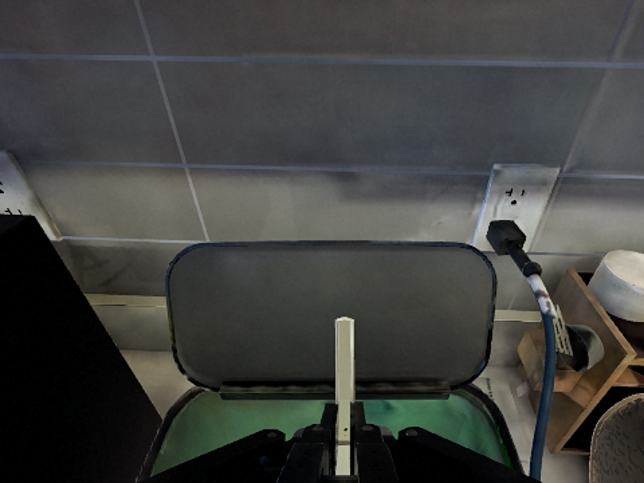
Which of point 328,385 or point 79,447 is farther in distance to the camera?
point 79,447

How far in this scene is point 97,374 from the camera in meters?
0.333

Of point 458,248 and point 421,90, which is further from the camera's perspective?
point 421,90

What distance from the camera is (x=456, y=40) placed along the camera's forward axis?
28.0cm

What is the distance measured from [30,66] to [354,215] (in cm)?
34.2

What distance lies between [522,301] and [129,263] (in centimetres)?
53.7

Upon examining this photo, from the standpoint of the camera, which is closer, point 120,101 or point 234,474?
point 234,474

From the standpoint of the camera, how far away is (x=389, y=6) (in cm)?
27.4

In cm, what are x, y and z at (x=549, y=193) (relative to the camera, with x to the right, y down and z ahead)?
(24.5, -5.1, 34.0)

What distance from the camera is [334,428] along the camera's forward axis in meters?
0.153

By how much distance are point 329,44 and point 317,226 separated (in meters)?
0.191

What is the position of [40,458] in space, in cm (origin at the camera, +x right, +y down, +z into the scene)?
(-21.3, 16.6, 28.2)

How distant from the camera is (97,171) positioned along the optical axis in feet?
1.327

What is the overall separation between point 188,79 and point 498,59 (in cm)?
28.3

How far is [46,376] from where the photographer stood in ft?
0.930

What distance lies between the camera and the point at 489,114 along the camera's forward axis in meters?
0.310

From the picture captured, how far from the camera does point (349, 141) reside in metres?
0.344
